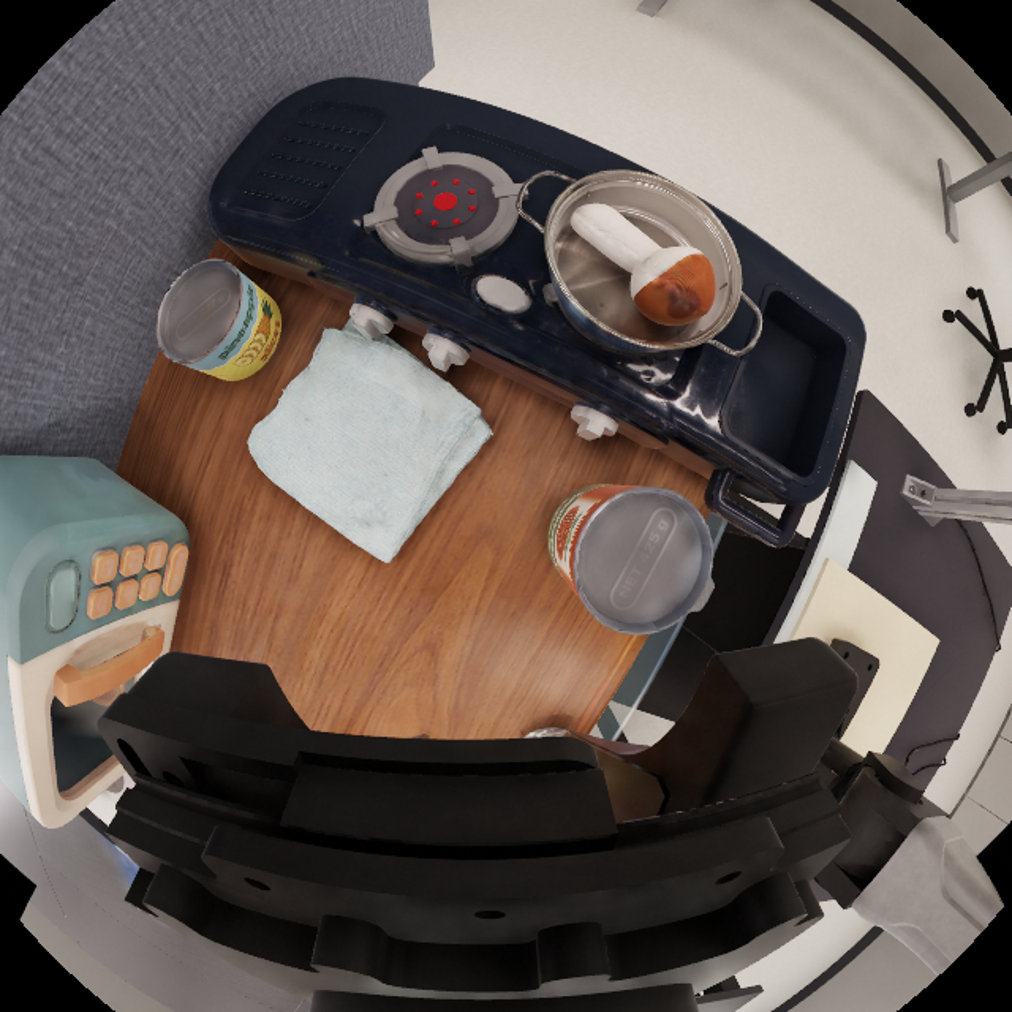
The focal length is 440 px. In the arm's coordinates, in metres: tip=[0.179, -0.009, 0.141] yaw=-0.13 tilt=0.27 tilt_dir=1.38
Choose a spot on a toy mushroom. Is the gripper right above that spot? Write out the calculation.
Toy mushroom: at (672, 272)
Where the gripper would land: (492, 633)
Error right in the image ~ 0.081 m
Error up in the image ~ 0.185 m
Image right, in the arm's axes = (cos(yaw), sin(yaw)) = (cos(-0.13), sin(-0.13)) = (0.992, -0.130)
Image up, in the arm's axes = (-sin(yaw), cos(yaw)) = (0.130, 0.992)
Move = error right * image right + error up * image up = 0.081 * (0.992, -0.130) + 0.185 * (0.130, 0.992) = (0.104, 0.173) m
New position = tip + move = (0.179, -0.009) + (0.104, 0.173) = (0.283, 0.164) m
Length of the move = sqrt(0.104**2 + 0.173**2) = 0.202 m
Lined up (within 0.02 m)? 0.202 >= 0.02, so no
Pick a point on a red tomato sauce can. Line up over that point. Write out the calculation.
Red tomato sauce can: at (657, 562)
Where the gripper would land: (492, 633)
Error right in the image ~ 0.074 m
Error up in the image ~ 0.057 m
Image right, in the arm's axes = (cos(yaw), sin(yaw)) = (cos(-0.13), sin(-0.13)) = (0.992, -0.130)
Image up, in the arm's axes = (-sin(yaw), cos(yaw)) = (0.130, 0.992)
Move = error right * image right + error up * image up = 0.074 * (0.992, -0.130) + 0.057 * (0.130, 0.992) = (0.081, 0.047) m
New position = tip + move = (0.179, -0.009) + (0.081, 0.047) = (0.260, 0.038) m
Length of the move = sqrt(0.081**2 + 0.047**2) = 0.094 m
Lined up already (within 0.02 m)? 0.094 >= 0.02, so no
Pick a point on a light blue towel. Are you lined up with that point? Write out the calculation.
Light blue towel: at (339, 451)
Where the gripper would land: (492, 633)
Error right in the image ~ -0.084 m
Error up in the image ~ 0.113 m
Image right, in the arm's axes = (cos(yaw), sin(yaw)) = (cos(-0.13), sin(-0.13)) = (0.992, -0.130)
Image up, in the arm's axes = (-sin(yaw), cos(yaw)) = (0.130, 0.992)
Move = error right * image right + error up * image up = -0.084 * (0.992, -0.130) + 0.113 * (0.130, 0.992) = (-0.069, 0.123) m
New position = tip + move = (0.179, -0.009) + (-0.069, 0.123) = (0.110, 0.114) m
Length of the move = sqrt((-0.069)**2 + 0.123**2) = 0.141 m
Lined up (within 0.02 m)? 0.141 >= 0.02, so no
